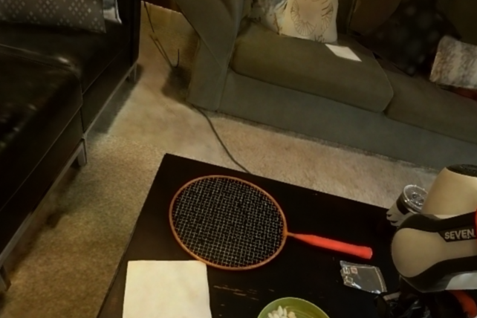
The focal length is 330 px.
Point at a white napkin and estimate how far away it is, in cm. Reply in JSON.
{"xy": [163, 306], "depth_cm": 64.7}
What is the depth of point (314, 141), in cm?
190.5
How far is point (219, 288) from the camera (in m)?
0.706
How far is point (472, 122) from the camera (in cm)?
173.2
